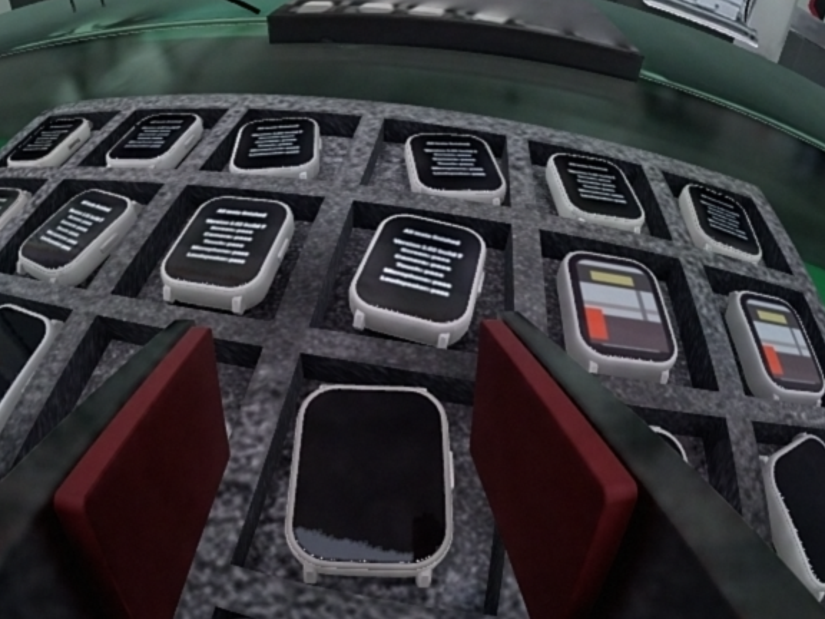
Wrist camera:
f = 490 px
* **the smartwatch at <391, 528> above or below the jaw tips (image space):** Below
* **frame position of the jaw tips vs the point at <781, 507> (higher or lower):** Higher
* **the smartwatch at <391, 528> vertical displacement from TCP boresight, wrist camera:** Down: 4.1cm
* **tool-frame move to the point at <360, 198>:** Right: 0.4cm; up: 2.1cm; forward: 11.1cm
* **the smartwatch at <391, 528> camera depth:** 10.0cm
